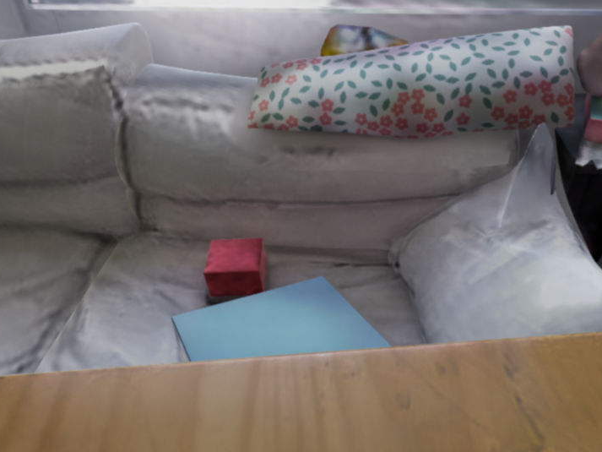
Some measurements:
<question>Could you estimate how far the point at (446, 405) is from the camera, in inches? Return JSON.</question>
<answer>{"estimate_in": 9.3}</answer>
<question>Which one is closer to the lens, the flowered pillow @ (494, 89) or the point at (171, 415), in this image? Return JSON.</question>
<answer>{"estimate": "point at (171, 415)"}</answer>
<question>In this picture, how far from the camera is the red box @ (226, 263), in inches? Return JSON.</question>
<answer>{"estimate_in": 45.7}</answer>
